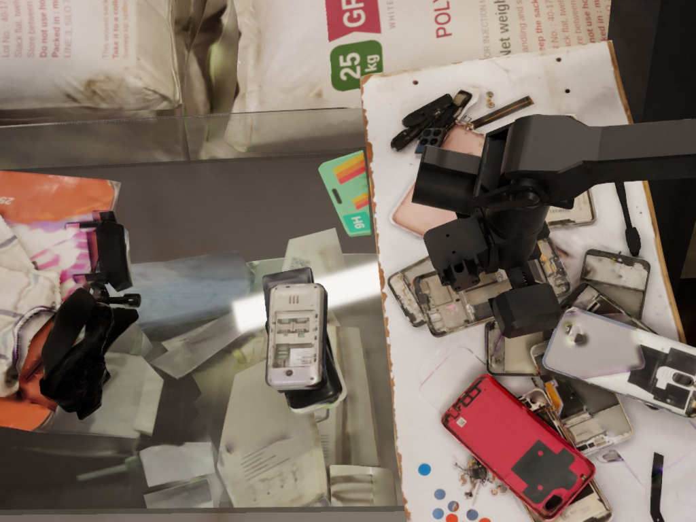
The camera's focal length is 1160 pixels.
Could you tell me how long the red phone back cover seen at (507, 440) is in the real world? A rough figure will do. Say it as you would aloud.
Sixteen centimetres.
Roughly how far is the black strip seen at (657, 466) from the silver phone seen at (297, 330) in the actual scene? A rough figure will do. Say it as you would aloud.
Forty-one centimetres.
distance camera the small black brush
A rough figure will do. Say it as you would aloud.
One hundred thirty-two centimetres.
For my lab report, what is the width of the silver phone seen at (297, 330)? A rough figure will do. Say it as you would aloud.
Seven centimetres.
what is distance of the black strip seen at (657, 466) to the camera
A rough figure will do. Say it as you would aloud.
One hundred twenty centimetres.
